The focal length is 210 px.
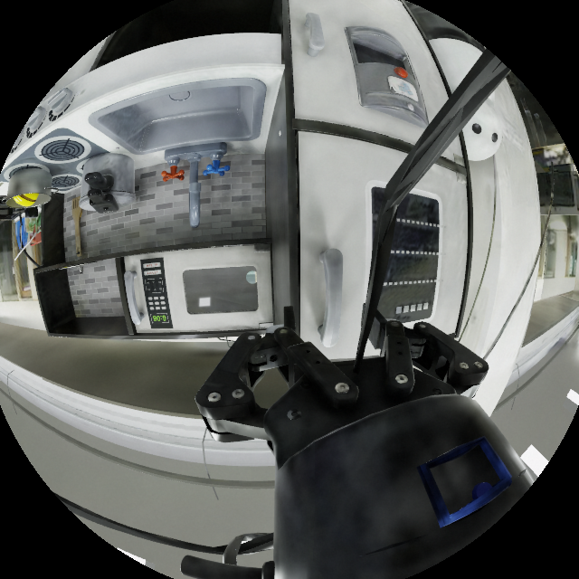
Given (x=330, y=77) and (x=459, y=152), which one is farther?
(x=459, y=152)

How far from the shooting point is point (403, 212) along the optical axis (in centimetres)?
21.9

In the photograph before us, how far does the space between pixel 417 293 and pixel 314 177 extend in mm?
193

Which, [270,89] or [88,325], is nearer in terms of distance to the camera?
[270,89]

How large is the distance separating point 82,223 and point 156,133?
0.33m

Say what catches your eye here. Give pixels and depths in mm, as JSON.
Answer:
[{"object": "wooden spatula", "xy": [76, 214], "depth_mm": 338}, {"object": "grey pot", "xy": [110, 167], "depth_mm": 253}, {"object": "microwave door", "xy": [238, 277], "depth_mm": 363}]

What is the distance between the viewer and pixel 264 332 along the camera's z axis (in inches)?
15.06

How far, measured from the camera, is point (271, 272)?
1.180 ft

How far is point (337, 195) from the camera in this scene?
202mm

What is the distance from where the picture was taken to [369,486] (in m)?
0.03

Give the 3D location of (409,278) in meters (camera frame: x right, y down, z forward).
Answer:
(0.150, -0.014, 0.241)

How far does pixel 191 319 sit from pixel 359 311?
0.29m

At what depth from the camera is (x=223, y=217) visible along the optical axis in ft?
1.44

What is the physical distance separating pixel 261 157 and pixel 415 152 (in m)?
0.46

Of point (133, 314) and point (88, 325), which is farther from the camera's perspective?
point (88, 325)

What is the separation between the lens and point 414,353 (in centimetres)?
11.8

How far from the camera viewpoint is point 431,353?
0.367 ft

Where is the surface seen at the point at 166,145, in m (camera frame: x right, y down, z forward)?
(-0.234, -0.273, 0.295)
